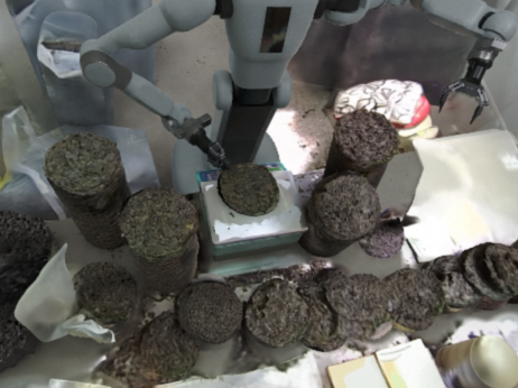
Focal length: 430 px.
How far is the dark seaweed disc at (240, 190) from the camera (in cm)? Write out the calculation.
Real span ≈ 20.8 cm
Endpoints: (217, 193), (277, 186)
Span in the image = √((277 - 217)² + (193 - 186)²) = 60 px
Distance = focal length · real span / span in the image = 430 · 20.8 / 60 = 149.1 cm
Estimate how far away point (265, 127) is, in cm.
176.4
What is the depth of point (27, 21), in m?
2.14
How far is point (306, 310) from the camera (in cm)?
142.1
